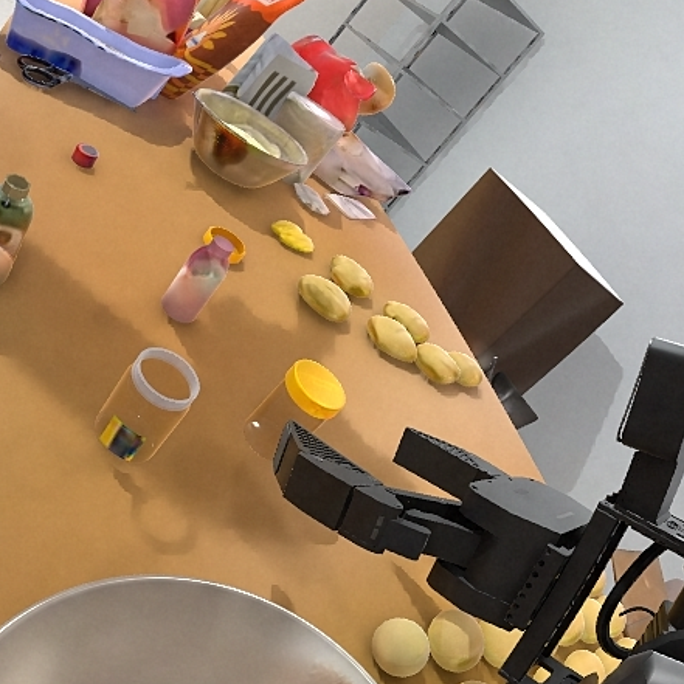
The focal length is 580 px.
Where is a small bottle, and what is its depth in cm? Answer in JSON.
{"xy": [211, 258], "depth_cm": 42.7}
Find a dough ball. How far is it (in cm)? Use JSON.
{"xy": [405, 636], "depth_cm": 32.3}
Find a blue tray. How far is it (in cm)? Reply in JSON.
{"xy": [96, 64], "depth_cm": 63.5}
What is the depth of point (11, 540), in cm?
24.5
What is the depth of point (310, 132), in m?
0.80
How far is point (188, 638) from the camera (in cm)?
20.8
